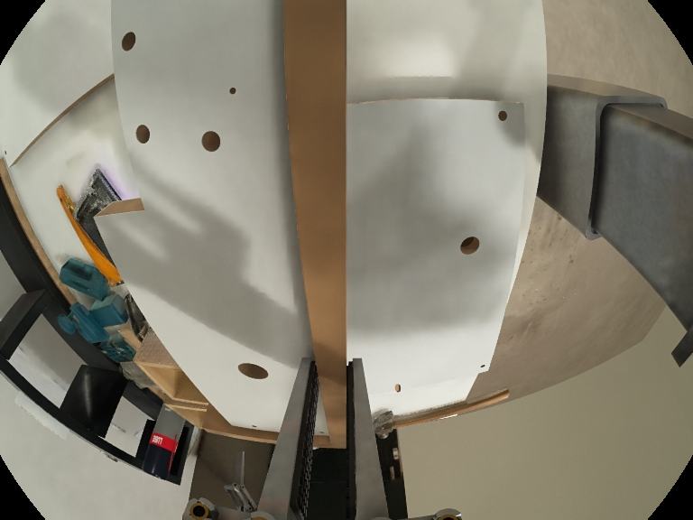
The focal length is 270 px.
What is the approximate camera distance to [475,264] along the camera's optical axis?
0.24 m

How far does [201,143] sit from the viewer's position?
69mm

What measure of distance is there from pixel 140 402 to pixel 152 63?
71.8 centimetres

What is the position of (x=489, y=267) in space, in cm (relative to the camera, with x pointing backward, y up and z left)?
(-23.8, -0.7, -13.7)

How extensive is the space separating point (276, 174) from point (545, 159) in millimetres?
284

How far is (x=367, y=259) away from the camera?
0.752ft

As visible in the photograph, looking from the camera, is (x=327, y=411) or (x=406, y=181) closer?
(x=327, y=411)

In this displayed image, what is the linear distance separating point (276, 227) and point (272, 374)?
0.10 meters

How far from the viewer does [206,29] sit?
48 millimetres

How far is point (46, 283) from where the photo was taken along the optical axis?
24.5 centimetres

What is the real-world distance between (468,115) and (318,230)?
0.15 meters

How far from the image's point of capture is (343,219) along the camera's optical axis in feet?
0.25

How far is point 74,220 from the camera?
21.1 centimetres

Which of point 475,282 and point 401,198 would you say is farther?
point 475,282

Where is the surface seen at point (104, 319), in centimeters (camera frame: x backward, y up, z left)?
(-28.5, -8.7, 35.7)

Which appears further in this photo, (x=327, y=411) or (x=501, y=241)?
(x=501, y=241)

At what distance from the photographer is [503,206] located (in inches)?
7.87

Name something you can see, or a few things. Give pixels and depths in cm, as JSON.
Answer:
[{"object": "teal block", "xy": [91, 285], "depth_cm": 25.0}]
